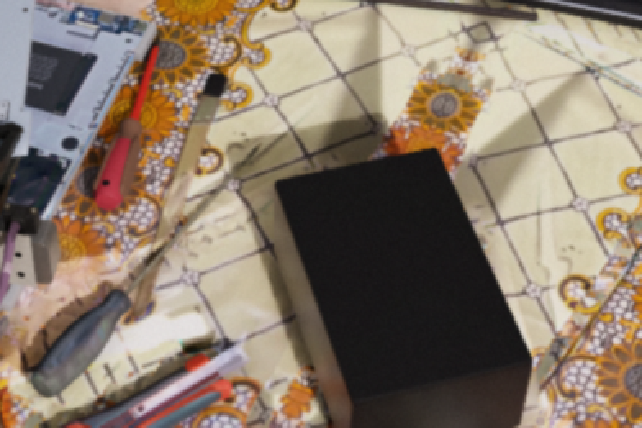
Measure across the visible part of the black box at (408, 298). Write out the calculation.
True size ≈ 14.7 cm
Edges: (303, 335), (492, 270)
Apparent size = √((492 - 303)² + (335 - 270)²) = 200 px
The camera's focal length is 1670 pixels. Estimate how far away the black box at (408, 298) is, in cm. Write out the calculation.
Distance = focal length · true size / apparent size = 1670 · 14.7 / 200 = 122.7 cm
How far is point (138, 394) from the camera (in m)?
1.198
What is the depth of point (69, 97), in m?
1.412
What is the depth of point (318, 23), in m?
1.481
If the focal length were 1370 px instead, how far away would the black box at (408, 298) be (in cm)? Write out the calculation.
Distance = focal length · true size / apparent size = 1370 · 14.7 / 200 = 100.7 cm
